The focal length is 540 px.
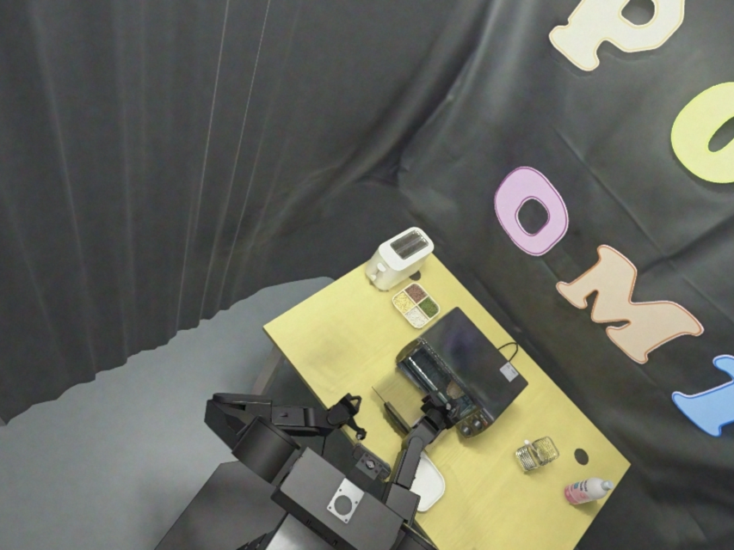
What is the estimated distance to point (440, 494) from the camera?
1731 mm

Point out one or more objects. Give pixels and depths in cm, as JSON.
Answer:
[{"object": "silver wire basket", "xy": [526, 462], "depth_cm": 190.0}]

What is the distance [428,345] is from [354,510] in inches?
28.45

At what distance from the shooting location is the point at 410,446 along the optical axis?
1606mm

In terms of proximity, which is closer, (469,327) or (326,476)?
(326,476)

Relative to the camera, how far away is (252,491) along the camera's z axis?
6.597ft

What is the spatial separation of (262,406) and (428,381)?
0.64 m

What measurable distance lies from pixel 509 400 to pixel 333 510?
84.3cm

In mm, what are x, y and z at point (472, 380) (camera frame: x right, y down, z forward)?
(343, 344, 1757)

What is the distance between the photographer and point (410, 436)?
162.9 cm

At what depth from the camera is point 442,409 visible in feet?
5.57

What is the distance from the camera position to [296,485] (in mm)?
1123

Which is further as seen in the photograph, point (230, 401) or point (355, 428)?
point (355, 428)

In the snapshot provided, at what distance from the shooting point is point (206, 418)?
1492mm

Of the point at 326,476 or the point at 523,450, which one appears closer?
the point at 326,476

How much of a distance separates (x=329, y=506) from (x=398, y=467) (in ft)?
1.64

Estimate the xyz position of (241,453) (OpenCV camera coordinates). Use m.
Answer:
(-0.271, 0.385, 1.141)

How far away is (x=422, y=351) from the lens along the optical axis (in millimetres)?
1950
